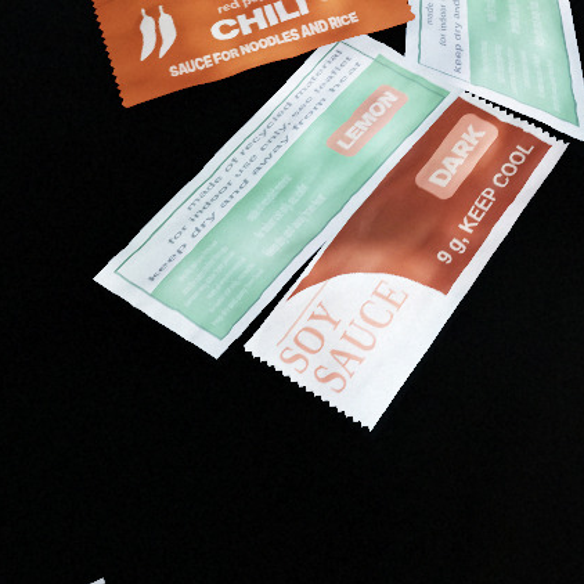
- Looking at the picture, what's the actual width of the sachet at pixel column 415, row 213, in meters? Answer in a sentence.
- I'd say 0.035 meters.
